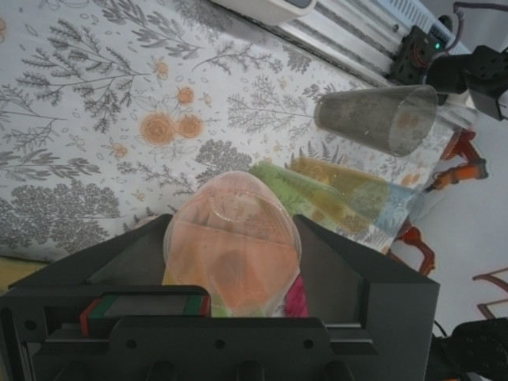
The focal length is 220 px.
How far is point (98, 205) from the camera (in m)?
0.288
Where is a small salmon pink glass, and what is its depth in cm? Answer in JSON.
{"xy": [215, 247], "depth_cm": 18.3}
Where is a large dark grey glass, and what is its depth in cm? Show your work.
Location: (398, 127)
Edges: (374, 88), (378, 151)
Span in the image = √((378 - 374)² + (151 - 88)²) = 63 px
Physical span ≈ 8.2 cm
Distance from the camera = focal length × physical span / span in the image = 220 × 8.2 / 63 = 28.6 cm
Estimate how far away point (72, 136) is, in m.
0.248
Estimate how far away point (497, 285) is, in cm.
54.1
